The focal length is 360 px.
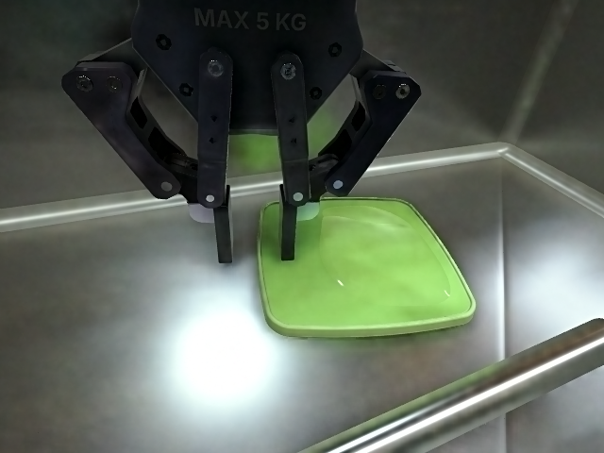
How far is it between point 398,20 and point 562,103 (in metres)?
0.147

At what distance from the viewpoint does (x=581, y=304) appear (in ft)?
0.615

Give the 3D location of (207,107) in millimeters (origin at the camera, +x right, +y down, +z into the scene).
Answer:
(-35, -44, 133)

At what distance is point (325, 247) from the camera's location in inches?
8.08

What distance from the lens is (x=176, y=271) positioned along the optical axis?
0.191 m

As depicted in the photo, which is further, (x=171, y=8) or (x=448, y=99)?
(x=448, y=99)

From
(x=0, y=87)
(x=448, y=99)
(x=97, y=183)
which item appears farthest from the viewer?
(x=448, y=99)

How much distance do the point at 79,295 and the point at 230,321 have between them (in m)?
0.075

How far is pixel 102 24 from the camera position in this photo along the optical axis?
0.174m

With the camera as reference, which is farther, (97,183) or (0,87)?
(97,183)

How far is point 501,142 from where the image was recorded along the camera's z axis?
12.53 inches

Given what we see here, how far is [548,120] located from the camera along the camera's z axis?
11.09 inches

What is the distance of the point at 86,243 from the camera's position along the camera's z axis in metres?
0.203

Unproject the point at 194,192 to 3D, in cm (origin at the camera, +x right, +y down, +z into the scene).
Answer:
(-4.9, -1.5, 16.6)

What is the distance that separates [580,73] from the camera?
0.254 meters

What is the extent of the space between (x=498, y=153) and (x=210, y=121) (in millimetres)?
278

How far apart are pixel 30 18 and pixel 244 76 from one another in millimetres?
112
